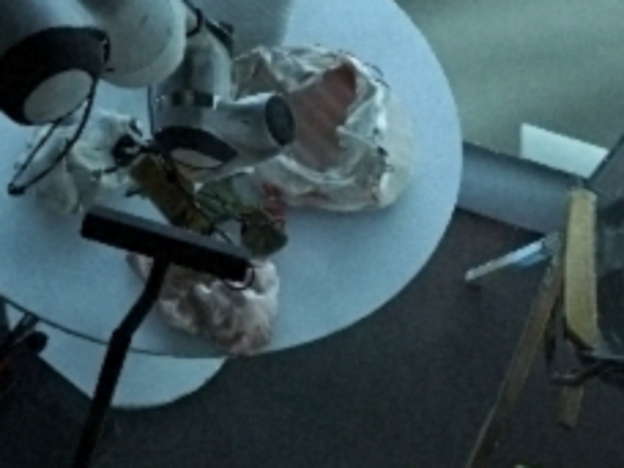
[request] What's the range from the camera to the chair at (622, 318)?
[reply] 7.8 feet
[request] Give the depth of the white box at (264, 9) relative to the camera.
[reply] 6.2 feet
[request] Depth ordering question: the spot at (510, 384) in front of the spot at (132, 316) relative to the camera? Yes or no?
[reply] No
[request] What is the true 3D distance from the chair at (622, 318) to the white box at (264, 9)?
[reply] 3.4 feet
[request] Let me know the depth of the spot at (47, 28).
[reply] 3.2 feet
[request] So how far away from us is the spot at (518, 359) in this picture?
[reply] 7.6 feet
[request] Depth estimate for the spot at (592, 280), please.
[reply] 7.1 feet
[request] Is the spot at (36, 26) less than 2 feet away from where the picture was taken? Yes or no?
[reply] No
